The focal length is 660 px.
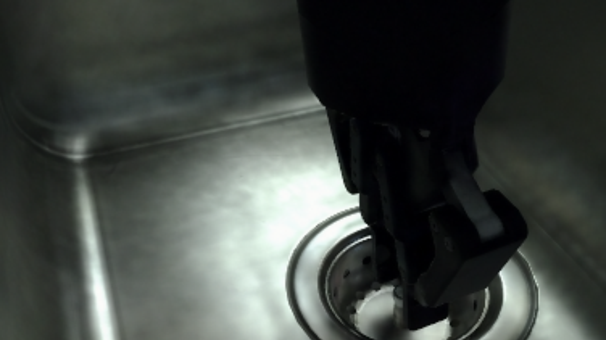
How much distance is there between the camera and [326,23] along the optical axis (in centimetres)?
21.5

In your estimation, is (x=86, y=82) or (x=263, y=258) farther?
(x=86, y=82)

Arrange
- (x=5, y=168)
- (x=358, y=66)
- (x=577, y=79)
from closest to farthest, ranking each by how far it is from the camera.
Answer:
(x=358, y=66) < (x=5, y=168) < (x=577, y=79)

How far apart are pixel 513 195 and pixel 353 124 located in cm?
13.8

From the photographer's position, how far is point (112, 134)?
0.418 m

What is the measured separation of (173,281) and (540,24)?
0.243 metres

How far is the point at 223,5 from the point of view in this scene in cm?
42.1

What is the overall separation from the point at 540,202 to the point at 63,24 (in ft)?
0.960

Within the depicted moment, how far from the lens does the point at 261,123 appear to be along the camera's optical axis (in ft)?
1.417

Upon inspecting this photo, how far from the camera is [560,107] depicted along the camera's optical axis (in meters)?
0.368

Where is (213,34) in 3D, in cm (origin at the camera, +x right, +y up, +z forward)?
(-5.8, 8.7, 43.0)

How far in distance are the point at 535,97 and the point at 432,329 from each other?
15.2 centimetres

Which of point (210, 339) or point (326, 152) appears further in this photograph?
point (326, 152)

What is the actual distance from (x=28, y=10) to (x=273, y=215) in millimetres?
180

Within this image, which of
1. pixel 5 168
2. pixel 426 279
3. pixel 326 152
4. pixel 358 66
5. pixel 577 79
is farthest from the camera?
pixel 326 152

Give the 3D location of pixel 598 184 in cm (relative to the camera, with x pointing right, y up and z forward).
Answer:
(15.5, -0.8, 34.2)

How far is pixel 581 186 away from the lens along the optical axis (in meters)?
0.350

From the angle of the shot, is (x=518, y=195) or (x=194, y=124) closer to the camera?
(x=518, y=195)

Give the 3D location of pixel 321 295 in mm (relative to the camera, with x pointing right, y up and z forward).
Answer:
(9, -61, 314)

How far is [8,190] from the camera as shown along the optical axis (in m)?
0.309

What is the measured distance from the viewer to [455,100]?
8.69 inches

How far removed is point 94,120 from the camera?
41.9 centimetres
